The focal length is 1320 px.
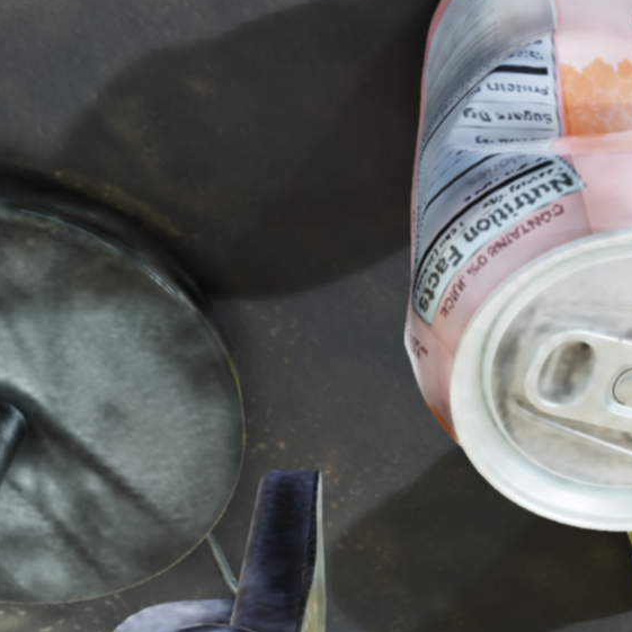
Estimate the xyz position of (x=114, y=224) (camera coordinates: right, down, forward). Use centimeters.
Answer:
(-4.6, -2.1, 30.5)

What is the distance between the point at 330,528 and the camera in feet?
1.188

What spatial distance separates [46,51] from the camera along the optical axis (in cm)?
29.3

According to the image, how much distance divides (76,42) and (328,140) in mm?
59

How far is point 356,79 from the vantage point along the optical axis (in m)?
0.292

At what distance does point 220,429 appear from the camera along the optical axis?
320 mm

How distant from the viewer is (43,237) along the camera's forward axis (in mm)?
295

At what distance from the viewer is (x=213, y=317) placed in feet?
1.041

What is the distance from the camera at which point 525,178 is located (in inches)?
7.35

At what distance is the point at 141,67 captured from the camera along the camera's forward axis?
29.4 centimetres

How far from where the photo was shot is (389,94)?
29.3cm

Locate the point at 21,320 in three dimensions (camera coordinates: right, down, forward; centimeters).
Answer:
(-6.8, 0.1, 30.7)

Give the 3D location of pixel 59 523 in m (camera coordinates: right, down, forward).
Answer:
(-0.066, 0.053, 0.339)

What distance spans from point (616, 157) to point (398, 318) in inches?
5.71
